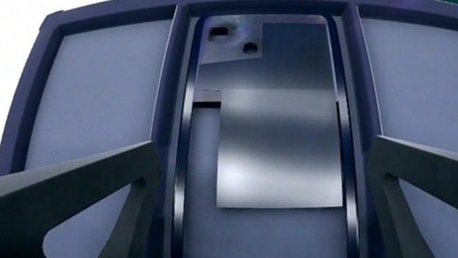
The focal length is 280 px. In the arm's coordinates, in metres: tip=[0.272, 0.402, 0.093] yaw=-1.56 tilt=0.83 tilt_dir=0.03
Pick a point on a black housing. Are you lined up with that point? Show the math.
Black housing: at (280, 112)
Spot straight below the gripper: (263, 164)
Error right in the picture ≈ 0.007 m
Error up in the picture ≈ 0.021 m
Picture right, in the arm's axes = (cos(yaw), sin(yaw)) = (cos(-1.56), sin(-1.56)) = (0.011, -1.000)
Picture up, in the arm's axes = (-sin(yaw), cos(yaw)) = (1.000, 0.011)
Move = error right × picture right + error up × picture up = 0.007 × (0.011, -1.000) + 0.021 × (1.000, 0.011) = (0.021, -0.007) m
New position = tip + move = (0.272, 0.402) + (0.021, -0.007) = (0.293, 0.395) m
Length of the move = √(0.021² + (-0.007)²) = 0.022 m
Lined up (within 0.02 m)? 0.022 ≥ 0.02, so no
